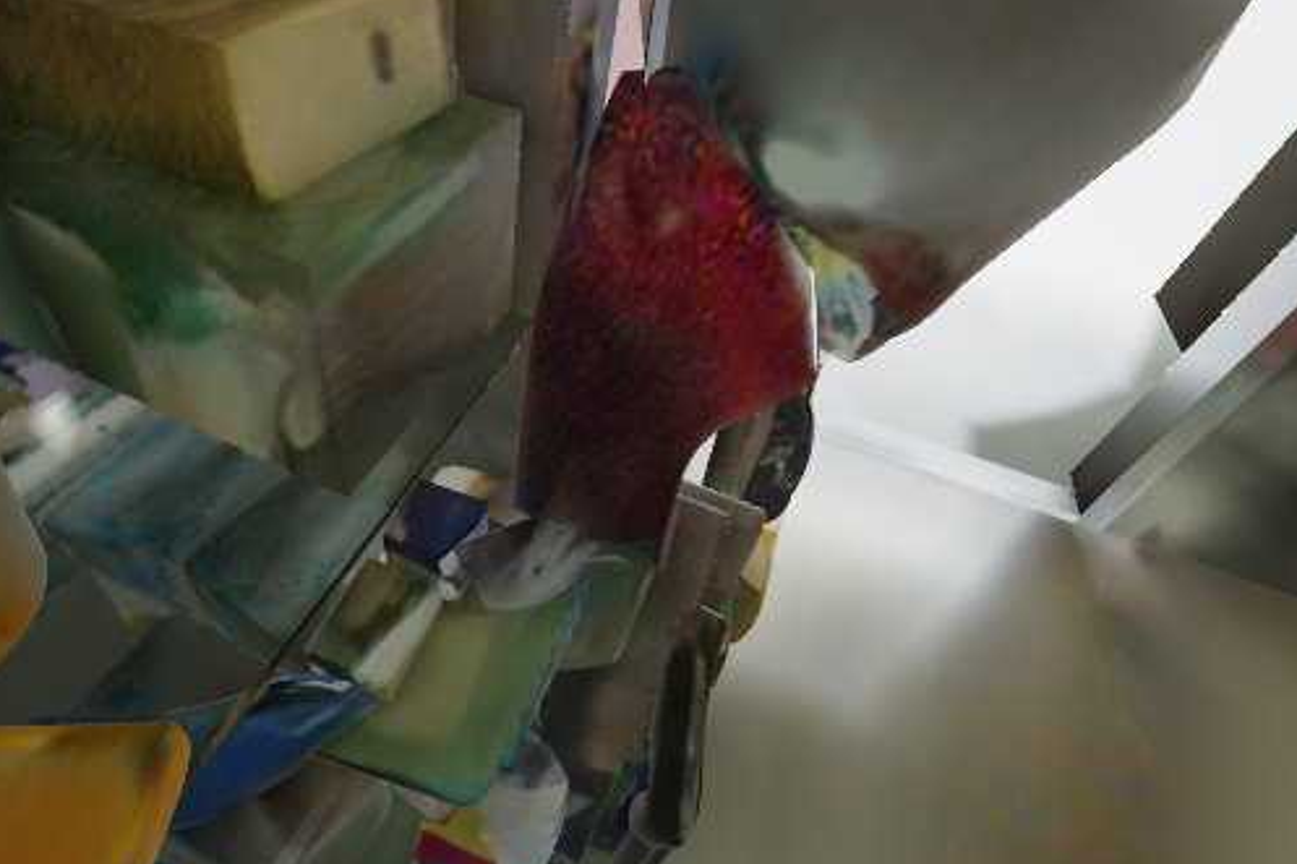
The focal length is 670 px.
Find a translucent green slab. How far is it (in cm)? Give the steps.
Pixel: (528, 713)
Edge pixels: (504, 772), (586, 586)
Size in pixels = sqrt((586 - 504)^2 + (772 - 586)^2) = 203 px
Real size ≈ 11.1 cm
Depth = focal length * real size / size in pixels = 670 * 11.1 / 203 = 36.6 cm
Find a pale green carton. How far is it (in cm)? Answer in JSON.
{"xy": [264, 319], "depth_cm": 23.1}
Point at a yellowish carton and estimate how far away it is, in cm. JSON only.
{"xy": [301, 56], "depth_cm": 21.7}
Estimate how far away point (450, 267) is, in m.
0.299
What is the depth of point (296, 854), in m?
0.309
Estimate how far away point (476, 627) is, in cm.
38.2
